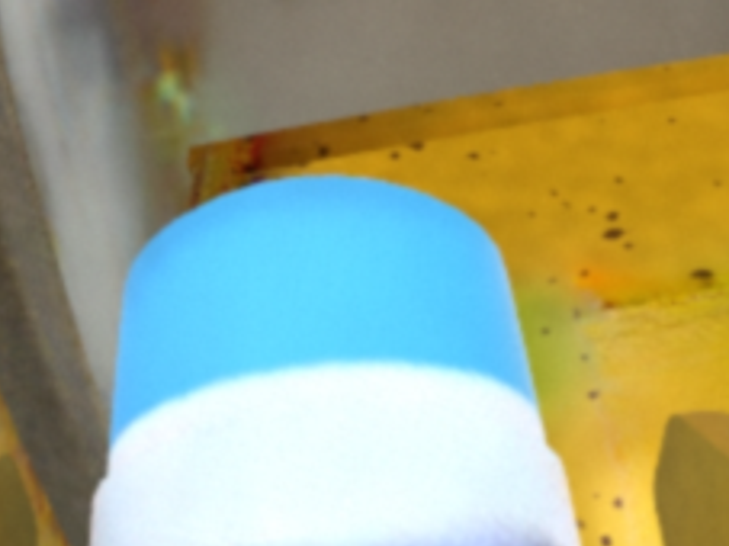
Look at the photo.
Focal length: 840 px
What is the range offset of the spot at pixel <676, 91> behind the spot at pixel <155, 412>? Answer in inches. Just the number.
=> 6.0
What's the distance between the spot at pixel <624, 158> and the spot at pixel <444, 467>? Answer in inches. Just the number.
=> 6.7
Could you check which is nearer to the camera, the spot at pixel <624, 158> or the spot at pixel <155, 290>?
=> spot at pixel <155, 290>
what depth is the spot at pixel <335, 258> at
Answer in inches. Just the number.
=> 3.6
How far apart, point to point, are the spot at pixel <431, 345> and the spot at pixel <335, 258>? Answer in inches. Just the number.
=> 0.6
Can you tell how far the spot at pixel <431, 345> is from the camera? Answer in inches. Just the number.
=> 3.5
